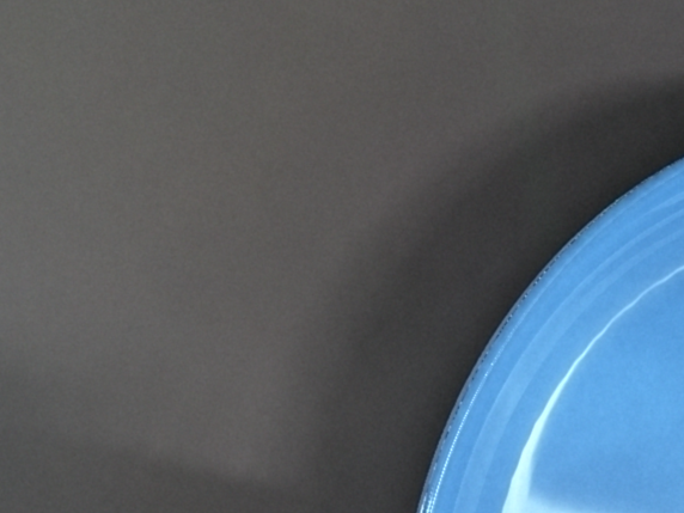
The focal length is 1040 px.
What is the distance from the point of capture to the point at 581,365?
0.678 ft

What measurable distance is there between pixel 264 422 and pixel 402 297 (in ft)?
0.12

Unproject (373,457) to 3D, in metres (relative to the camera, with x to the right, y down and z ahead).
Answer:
(0.006, 0.039, 0.202)

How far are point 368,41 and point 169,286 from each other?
6.1cm

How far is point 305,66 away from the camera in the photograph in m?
0.20

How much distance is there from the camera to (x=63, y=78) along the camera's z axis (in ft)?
0.63

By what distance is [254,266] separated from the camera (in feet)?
0.65

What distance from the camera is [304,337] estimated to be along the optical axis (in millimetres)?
200

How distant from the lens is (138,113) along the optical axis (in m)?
0.19

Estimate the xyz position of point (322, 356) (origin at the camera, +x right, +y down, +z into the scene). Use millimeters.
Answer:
(-4, 19, 200)

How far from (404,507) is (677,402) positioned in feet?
0.20

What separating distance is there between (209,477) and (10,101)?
3.01 inches

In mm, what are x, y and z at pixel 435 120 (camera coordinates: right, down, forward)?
(19, -27, 206)

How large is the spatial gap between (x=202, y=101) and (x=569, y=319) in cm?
8.2

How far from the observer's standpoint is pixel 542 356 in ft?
0.66

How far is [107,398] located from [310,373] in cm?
3.7

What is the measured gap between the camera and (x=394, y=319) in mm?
204

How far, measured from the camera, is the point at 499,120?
0.687 feet
